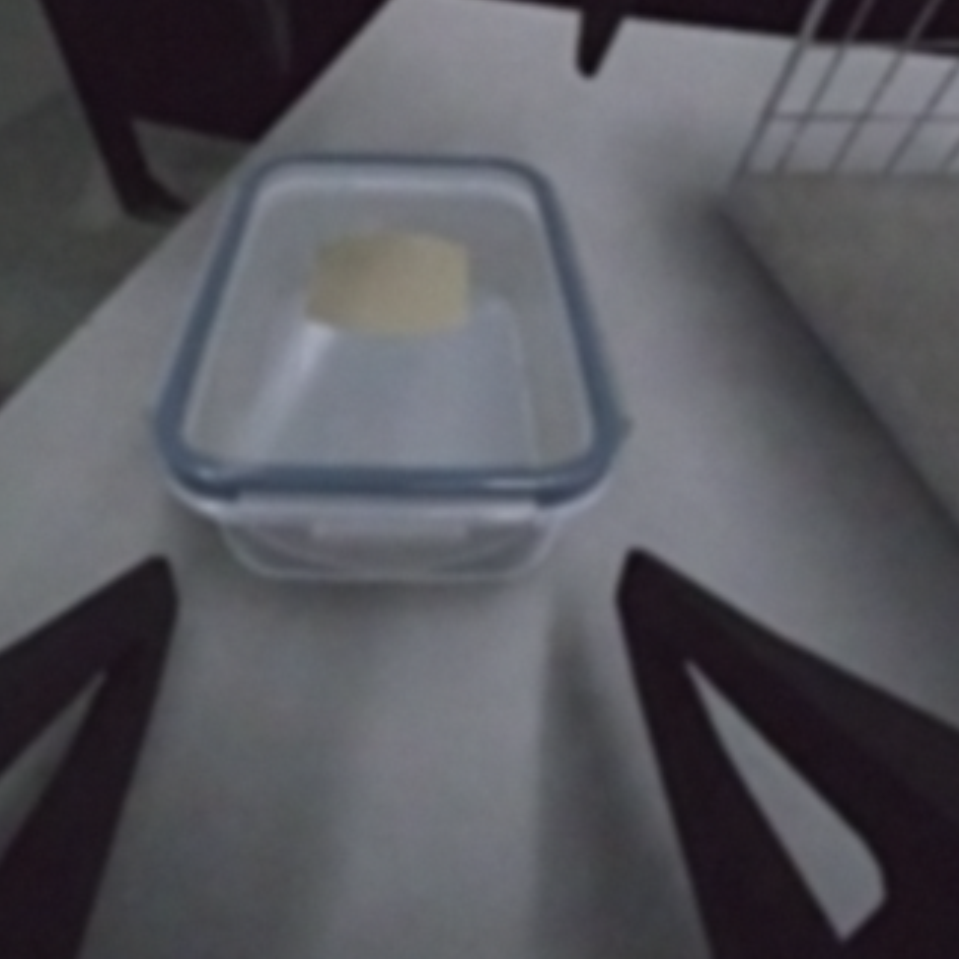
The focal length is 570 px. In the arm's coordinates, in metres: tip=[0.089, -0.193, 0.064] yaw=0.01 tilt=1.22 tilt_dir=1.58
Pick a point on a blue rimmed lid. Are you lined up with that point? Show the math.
Blue rimmed lid: pixel (309, 412)
Spot straight below the gripper: (397, 621)
Offset right in the picture ≈ -0.017 m
Offset up in the picture ≈ 0.020 m
Picture right, in the arm's axes = (cos(yaw), sin(yaw)) = (cos(0.01), sin(0.01)) = (1.000, 0.010)
Picture up, in the arm's axes = (-sin(yaw), cos(yaw)) = (-0.010, 1.000)
Move = offset right × picture right + offset up × picture up = -0.017 × (1.000, 0.010) + 0.020 × (-0.010, 1.000) = (-0.017, 0.020) m
New position = tip + move = (0.089, -0.193) + (-0.017, 0.020) = (0.072, -0.173) m
Distance to move = √((-0.017)² + 0.020²) = 0.026 m
Lined up (within 0.02 m)? 0.026 ≥ 0.02, so no
